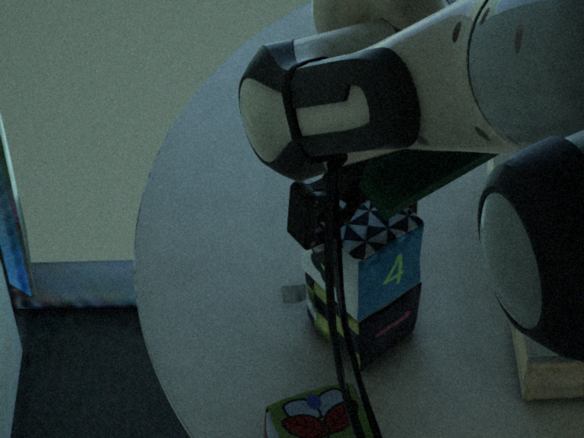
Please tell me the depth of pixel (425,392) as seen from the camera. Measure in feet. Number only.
4.7
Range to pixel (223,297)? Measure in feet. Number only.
5.0
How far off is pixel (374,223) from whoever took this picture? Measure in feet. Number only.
4.5
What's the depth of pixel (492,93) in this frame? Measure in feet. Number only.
2.8
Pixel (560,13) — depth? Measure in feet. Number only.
2.6
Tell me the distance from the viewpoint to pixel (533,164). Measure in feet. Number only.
2.4
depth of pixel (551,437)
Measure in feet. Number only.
4.6
